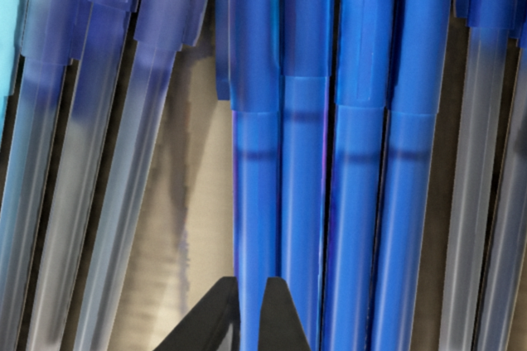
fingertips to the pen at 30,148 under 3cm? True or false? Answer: false
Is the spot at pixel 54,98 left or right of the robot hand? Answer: left
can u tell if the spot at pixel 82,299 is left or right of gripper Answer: left
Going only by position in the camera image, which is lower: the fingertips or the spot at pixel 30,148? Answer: the fingertips
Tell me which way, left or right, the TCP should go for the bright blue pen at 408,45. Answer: right
